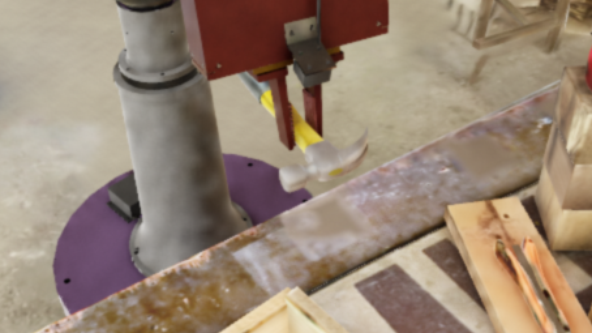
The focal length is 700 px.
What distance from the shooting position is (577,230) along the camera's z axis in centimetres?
76.2

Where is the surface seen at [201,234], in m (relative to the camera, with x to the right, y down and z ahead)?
(-0.178, 0.128, 1.326)

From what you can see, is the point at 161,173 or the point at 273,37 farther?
the point at 161,173

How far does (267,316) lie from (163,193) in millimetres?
686

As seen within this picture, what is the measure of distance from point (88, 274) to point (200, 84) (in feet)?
1.602

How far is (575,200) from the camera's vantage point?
0.735 metres

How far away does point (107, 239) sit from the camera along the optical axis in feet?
4.769

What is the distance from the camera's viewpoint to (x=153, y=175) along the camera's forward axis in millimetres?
1233

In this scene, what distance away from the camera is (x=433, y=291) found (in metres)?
0.745

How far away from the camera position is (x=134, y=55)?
1.114m

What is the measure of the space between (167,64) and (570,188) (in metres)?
0.654

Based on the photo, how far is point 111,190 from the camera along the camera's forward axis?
151.0 cm

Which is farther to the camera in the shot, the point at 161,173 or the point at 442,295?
the point at 161,173

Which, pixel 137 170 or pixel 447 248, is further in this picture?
pixel 137 170

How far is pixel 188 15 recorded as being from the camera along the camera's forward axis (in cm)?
53.8

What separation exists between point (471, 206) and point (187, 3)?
1.423 feet

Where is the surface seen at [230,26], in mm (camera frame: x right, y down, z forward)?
(-50, -105, 529)
